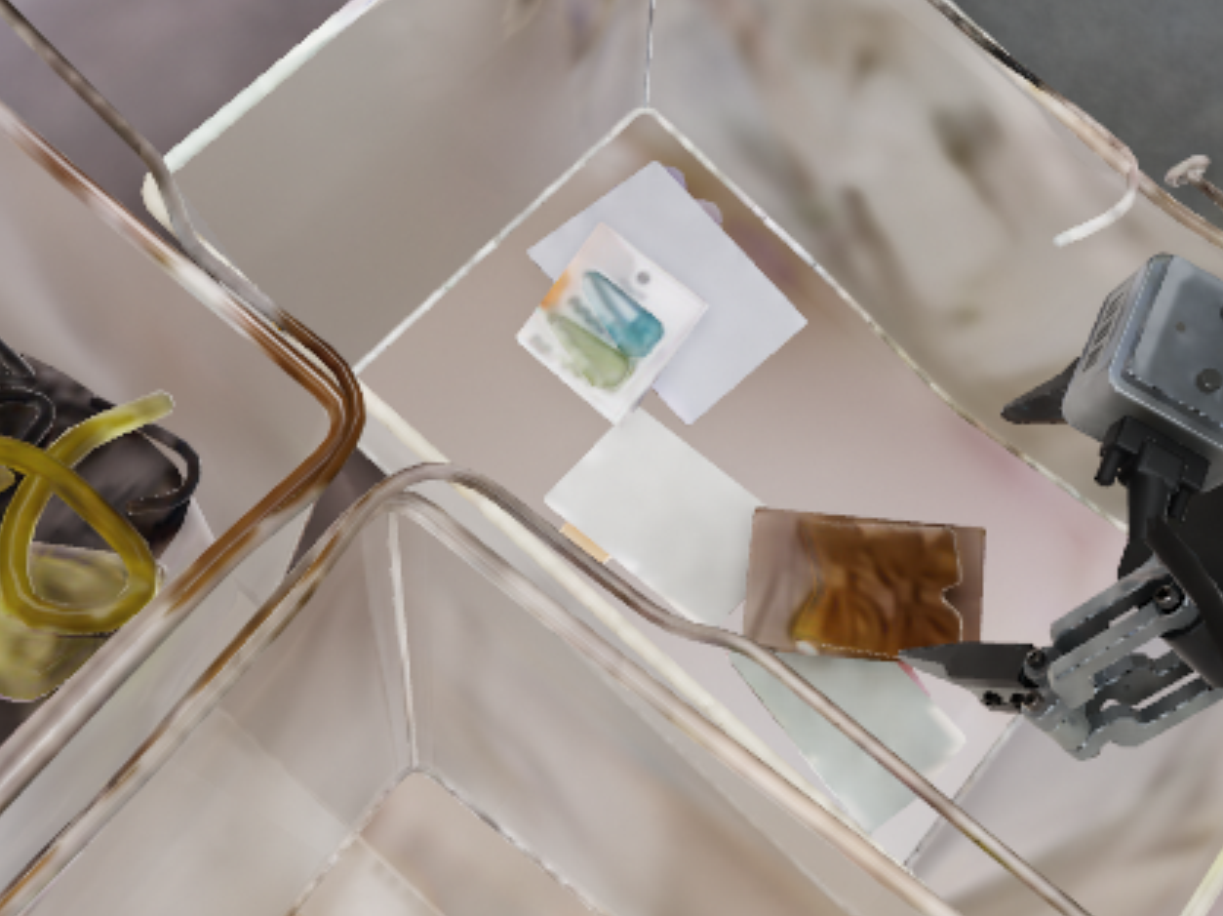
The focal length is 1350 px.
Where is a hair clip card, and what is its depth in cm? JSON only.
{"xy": [610, 335], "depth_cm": 57.7}
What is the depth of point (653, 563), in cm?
55.2
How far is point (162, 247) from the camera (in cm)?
28.2
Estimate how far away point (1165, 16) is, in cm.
46.2
